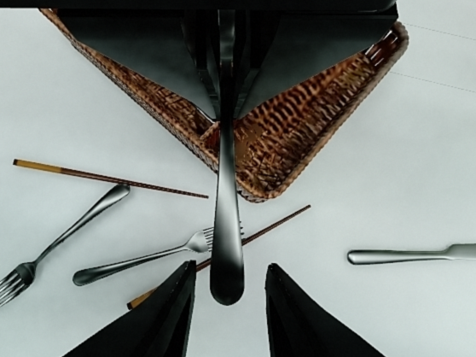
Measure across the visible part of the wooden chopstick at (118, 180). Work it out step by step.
Physical size ≈ 22.7 cm
Endpoints: (13, 162), (208, 197)
Size in the image = √((208 - 13)² + (197 - 162)²) = 198 px
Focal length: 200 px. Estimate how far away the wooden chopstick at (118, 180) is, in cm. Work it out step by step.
Depth = focal length · physical size / size in the image = 200 · 22.7 / 198 = 22.9 cm
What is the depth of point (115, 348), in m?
0.042
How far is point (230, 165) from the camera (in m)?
0.093
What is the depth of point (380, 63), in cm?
23.4
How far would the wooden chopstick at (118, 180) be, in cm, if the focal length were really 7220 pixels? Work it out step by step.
Depth = focal length · physical size / size in the image = 7220 · 22.7 / 198 = 827.7 cm
